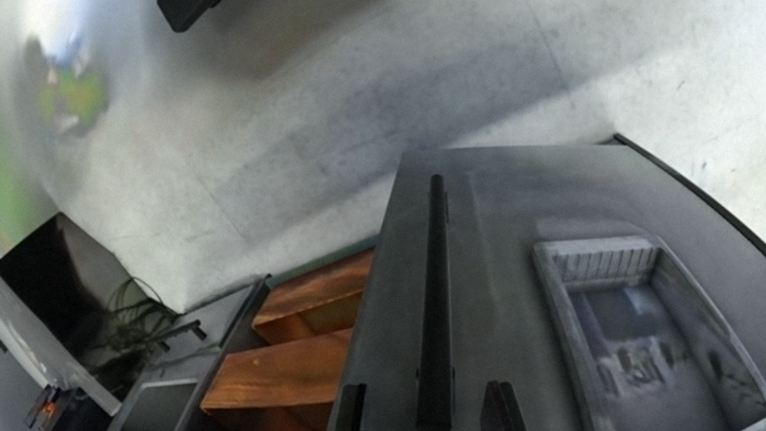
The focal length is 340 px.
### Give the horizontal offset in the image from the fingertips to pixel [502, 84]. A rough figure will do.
Right 0.13 metres

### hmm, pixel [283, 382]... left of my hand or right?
Left

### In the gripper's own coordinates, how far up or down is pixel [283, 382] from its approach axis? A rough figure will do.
Down 0.19 metres

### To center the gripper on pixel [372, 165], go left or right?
Left

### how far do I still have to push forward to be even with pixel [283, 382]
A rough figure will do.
0.19 metres

